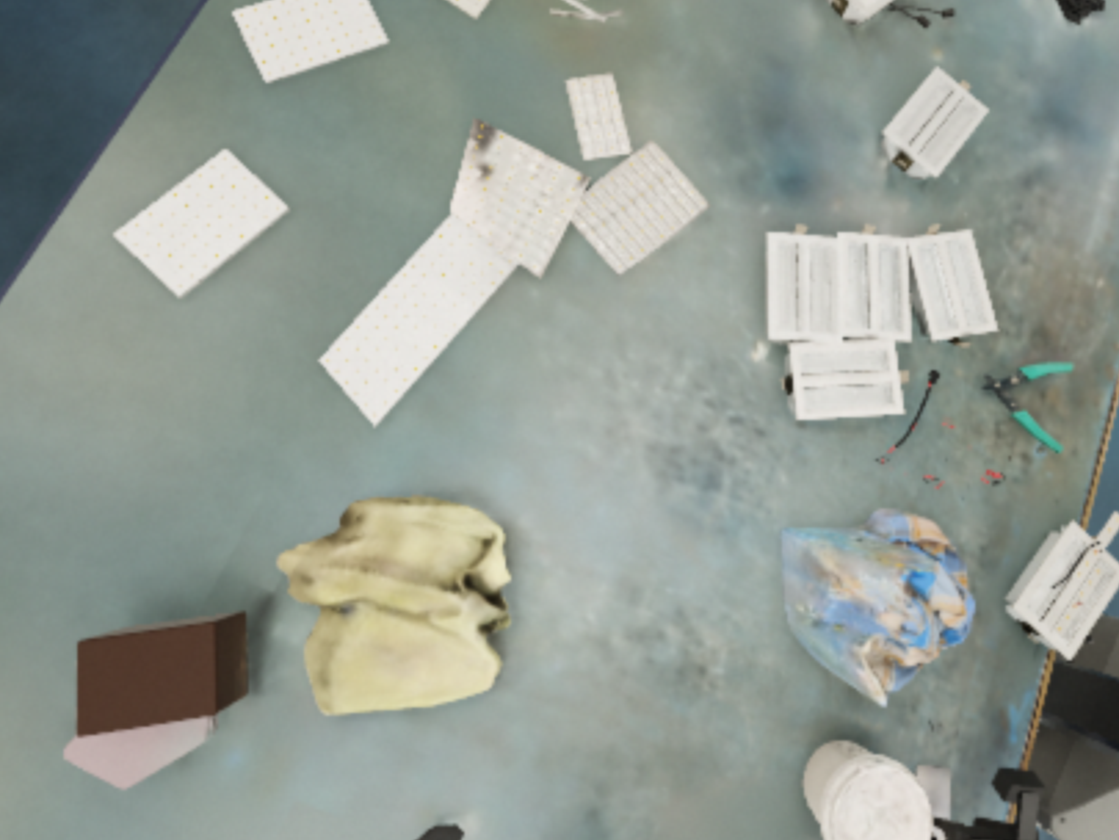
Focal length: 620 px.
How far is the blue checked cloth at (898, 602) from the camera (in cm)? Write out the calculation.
Real size ≈ 22.1 cm
Edges: (790, 624), (966, 589)
Size in pixels = √((966 - 790)² + (624 - 589)²) = 179 px
Distance from the camera = focal length × real size / size in pixels = 620 × 22.1 / 179 = 76.5 cm
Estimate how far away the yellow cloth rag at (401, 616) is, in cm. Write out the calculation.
Real size ≈ 24.6 cm
Edges: (380, 498), (417, 706)
Size in pixels = √((417 - 380)² + (706 - 498)²) = 211 px
Distance from the camera = focal length × real size / size in pixels = 620 × 24.6 / 211 = 72.3 cm
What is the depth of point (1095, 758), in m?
1.274
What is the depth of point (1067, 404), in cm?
92.5
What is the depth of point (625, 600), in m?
0.788
